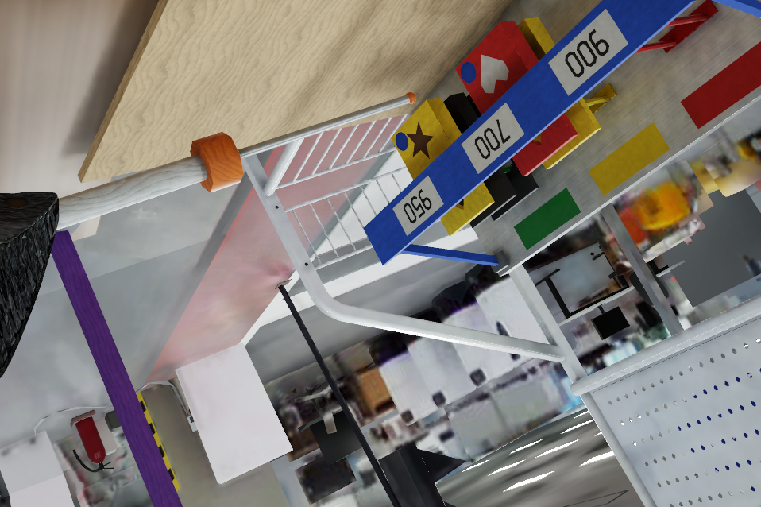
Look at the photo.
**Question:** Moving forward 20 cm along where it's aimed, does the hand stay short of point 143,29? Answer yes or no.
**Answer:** yes

